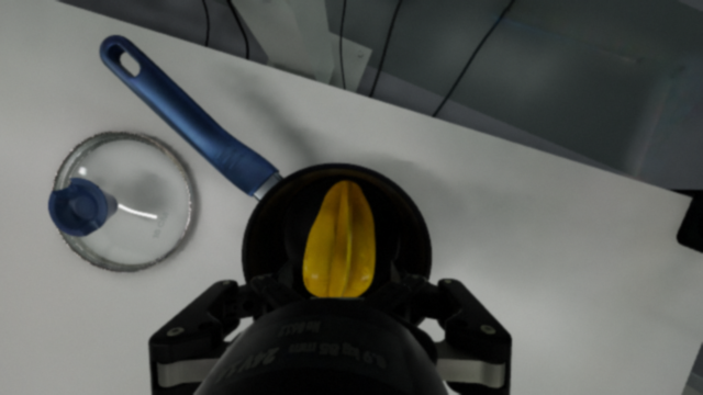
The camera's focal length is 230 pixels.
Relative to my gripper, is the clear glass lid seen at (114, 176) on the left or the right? left
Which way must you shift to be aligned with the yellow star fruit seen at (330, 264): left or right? left
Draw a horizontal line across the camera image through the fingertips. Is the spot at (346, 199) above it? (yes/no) yes
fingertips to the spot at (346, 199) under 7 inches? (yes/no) yes
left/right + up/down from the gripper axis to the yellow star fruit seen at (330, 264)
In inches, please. 0.6 inches left; 0.5 inches down
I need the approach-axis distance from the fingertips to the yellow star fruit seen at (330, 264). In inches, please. approximately 1.5 inches
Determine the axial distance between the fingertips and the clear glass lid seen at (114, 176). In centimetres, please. approximately 7.1 centimetres
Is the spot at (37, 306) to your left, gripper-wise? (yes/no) yes
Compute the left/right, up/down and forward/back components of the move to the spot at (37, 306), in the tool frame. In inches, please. 15.7 inches left; 3.4 inches down; 3.8 inches forward
